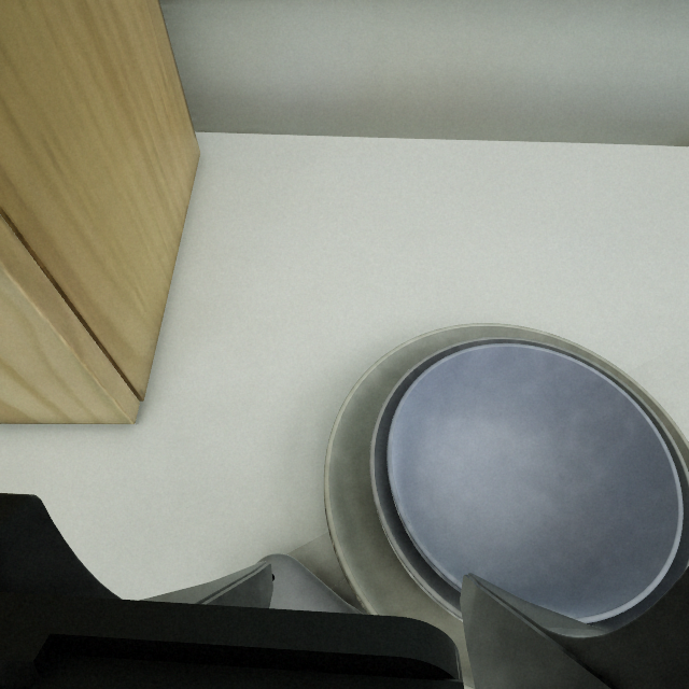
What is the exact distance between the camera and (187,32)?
0.520 metres

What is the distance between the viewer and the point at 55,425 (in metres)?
0.372

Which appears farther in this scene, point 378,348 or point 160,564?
point 378,348

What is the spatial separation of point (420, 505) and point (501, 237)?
10.80 inches

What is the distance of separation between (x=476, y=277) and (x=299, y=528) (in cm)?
25.6

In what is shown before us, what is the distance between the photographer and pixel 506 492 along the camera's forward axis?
1.077ft

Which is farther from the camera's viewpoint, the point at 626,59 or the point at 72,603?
the point at 626,59

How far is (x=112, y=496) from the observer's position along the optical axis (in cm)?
34.6

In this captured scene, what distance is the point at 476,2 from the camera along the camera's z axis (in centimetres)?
49.4

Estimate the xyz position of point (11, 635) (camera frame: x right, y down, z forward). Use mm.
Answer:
(-23, 20, 36)

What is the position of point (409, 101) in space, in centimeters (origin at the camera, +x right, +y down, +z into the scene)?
(7.3, -27.2, 58.0)

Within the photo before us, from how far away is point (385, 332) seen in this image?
41.9cm

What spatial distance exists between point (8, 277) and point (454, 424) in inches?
10.28

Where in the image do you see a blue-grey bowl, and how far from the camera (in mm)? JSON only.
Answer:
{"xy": [469, 451], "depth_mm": 340}

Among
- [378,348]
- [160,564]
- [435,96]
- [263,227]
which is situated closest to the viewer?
[160,564]

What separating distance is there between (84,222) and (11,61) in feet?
0.280

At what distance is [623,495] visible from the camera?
0.972 ft

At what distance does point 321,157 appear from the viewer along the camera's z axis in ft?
1.749
